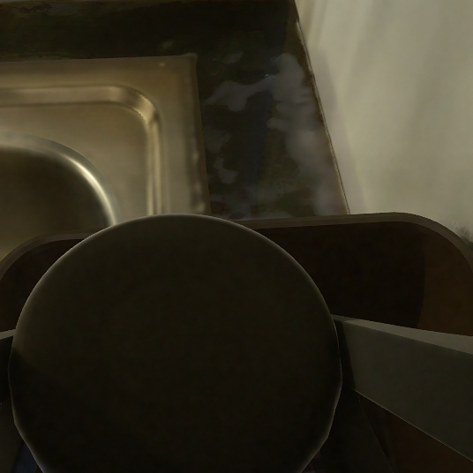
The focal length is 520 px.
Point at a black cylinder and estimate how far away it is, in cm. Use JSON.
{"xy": [124, 400], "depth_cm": 7.3}
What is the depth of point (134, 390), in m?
0.07
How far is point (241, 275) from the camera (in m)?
0.08
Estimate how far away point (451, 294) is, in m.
0.21
